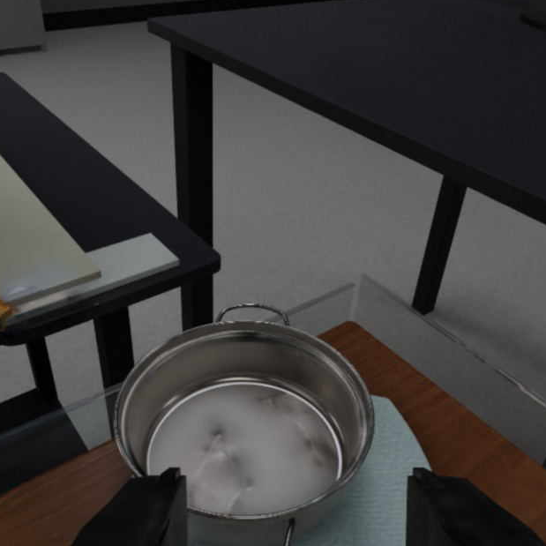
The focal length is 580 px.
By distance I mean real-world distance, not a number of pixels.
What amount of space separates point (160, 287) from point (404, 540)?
211mm

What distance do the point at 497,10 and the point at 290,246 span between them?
897mm

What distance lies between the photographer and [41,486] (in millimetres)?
237

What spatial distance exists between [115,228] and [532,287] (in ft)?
4.606

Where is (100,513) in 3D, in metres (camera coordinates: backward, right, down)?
(-0.109, -0.032, 0.045)

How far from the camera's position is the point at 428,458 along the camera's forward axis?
0.853 ft

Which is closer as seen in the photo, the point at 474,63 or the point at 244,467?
the point at 244,467

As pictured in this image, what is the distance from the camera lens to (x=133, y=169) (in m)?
2.007

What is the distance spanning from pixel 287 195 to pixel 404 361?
1.632 metres

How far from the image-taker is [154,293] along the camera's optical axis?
36.6 cm

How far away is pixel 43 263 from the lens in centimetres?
35.6

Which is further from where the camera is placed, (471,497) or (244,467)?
(244,467)

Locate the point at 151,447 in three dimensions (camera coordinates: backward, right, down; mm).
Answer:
(-244, -51, 73)

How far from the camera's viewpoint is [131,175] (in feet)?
6.455

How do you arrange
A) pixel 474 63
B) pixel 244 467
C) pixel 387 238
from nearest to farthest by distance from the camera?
pixel 244 467 < pixel 474 63 < pixel 387 238

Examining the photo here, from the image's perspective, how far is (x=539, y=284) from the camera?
1.575 meters

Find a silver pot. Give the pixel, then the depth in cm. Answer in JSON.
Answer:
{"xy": [216, 415], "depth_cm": 26.0}

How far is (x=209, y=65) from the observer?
732 mm
